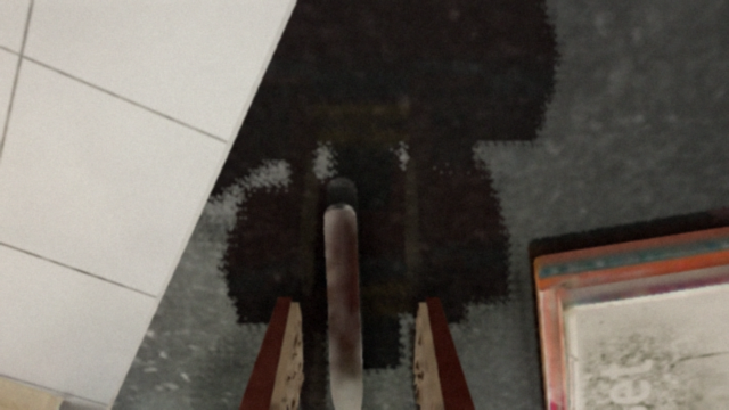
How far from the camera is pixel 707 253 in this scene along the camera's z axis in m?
0.154

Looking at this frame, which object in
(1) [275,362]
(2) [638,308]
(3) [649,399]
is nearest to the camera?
(1) [275,362]

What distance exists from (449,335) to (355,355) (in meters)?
0.037

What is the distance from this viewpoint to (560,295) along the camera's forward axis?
16.0 cm

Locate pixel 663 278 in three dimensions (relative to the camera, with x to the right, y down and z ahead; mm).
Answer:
(75, 18, 156)

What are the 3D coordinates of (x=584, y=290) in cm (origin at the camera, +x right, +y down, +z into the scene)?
(5.6, 2.2, 15.9)

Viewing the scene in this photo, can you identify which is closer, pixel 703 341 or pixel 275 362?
pixel 275 362

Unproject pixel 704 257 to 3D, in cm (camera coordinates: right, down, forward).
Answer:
(8.4, 1.3, 15.5)

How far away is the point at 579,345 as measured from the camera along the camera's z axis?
6.50 inches

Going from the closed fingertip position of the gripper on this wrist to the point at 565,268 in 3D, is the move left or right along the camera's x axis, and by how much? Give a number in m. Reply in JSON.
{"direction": "right", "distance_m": 0.052}

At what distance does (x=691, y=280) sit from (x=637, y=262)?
0.53 inches

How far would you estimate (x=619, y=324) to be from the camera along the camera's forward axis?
160 millimetres

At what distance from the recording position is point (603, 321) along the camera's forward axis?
0.160m

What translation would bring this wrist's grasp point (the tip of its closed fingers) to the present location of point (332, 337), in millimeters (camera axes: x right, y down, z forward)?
(-7, 1, 4)

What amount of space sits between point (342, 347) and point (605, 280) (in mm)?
71

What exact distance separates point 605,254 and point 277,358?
86 millimetres

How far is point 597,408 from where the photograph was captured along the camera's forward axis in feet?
0.594

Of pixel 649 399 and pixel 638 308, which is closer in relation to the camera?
pixel 638 308

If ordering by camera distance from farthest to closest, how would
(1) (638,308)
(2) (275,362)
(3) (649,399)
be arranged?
(3) (649,399), (1) (638,308), (2) (275,362)

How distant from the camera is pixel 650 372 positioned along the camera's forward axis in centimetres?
17.2

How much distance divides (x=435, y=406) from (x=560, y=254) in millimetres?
59

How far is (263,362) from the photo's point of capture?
5.37 inches

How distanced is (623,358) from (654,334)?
11 mm

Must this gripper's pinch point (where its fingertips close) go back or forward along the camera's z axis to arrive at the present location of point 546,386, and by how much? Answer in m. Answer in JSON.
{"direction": "forward", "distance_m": 0.022}

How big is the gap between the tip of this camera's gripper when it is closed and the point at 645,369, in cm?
7.9

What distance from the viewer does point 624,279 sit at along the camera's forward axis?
15.9 cm
